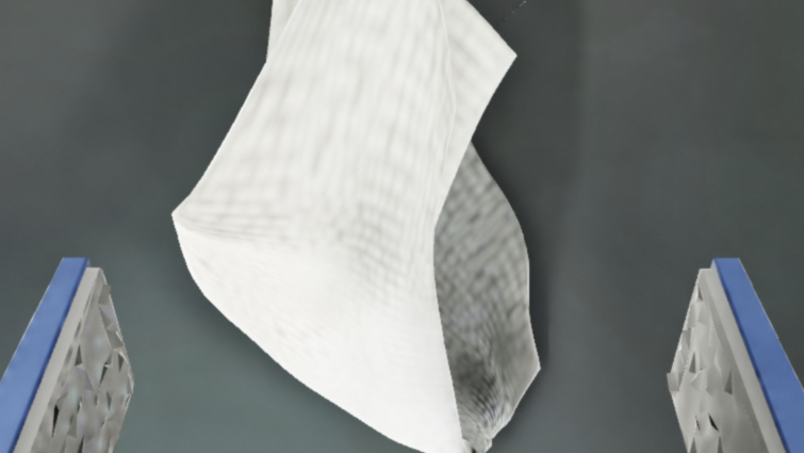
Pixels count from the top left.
Need the left-right offset of the cloth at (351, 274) wrt the fingertips. Spell it out.

eleven millimetres to the left

Need the left-right offset of the point at (141, 183) wrt the fingertips. Spell it out.

seventy-seven millimetres to the left

Need the left-right offset of the point at (554, 291) wrt the fingertips. Spell it out.

forty-five millimetres to the right

